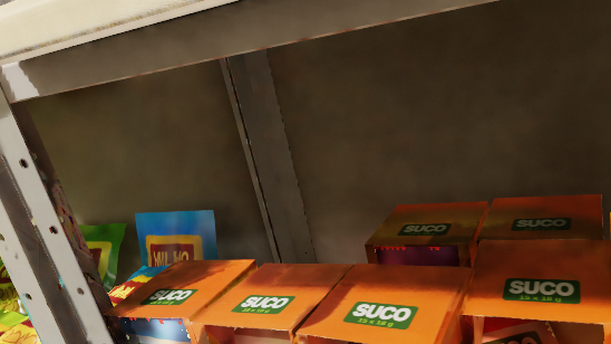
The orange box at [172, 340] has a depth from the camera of 38 centimeters.
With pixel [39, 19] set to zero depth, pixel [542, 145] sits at 28 centimeters.
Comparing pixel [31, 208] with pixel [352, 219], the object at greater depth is pixel [352, 219].
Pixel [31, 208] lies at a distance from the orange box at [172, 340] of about 14 centimeters.
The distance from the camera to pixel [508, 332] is 35 centimeters.
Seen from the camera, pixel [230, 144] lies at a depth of 67 centimeters.
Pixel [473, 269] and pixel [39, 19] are 28 centimeters apart.
